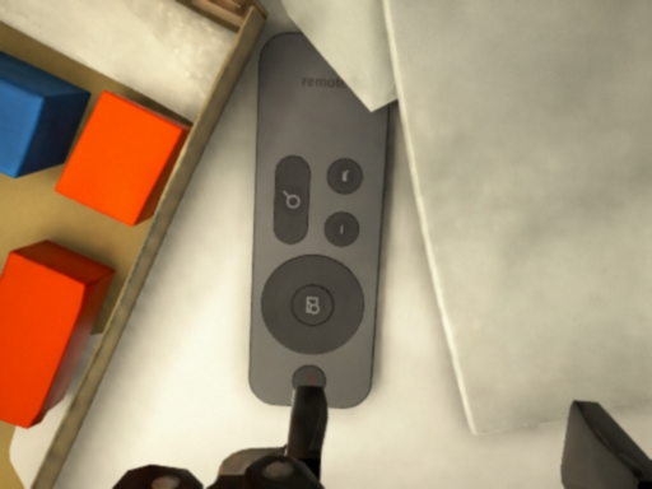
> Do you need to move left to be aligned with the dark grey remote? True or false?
True.
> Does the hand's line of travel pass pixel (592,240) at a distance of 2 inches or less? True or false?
False.
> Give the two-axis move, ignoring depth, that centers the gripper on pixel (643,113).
Move 3.3 inches right and 3.0 inches up.
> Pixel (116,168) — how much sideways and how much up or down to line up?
Jog 3.9 inches left and 2.3 inches up.
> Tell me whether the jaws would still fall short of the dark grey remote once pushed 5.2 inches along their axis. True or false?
False.
